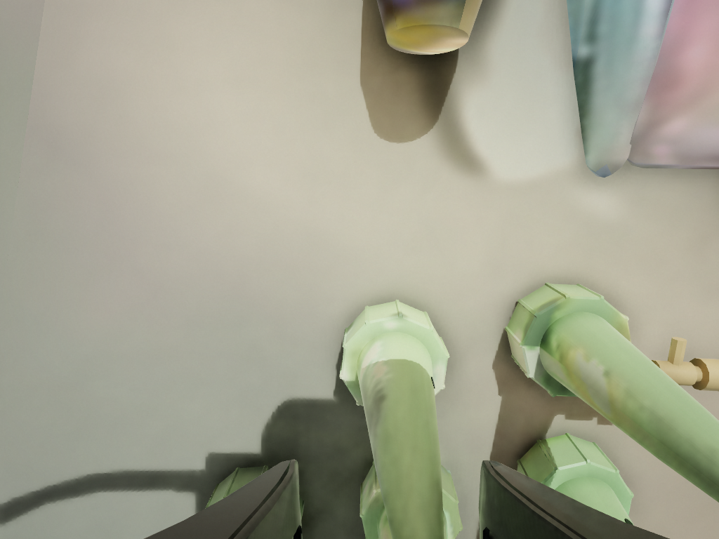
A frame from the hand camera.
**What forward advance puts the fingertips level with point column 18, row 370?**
65 millimeters.

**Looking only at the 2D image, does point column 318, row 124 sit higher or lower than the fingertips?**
Higher.

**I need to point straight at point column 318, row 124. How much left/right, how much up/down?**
Left: 17 millimeters, up: 76 millimeters.

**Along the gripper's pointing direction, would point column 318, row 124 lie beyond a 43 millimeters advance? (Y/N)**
Y.

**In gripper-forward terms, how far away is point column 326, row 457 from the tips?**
64 millimeters.

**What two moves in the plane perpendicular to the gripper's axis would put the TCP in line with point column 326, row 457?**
Left: 16 millimeters, down: 32 millimeters.

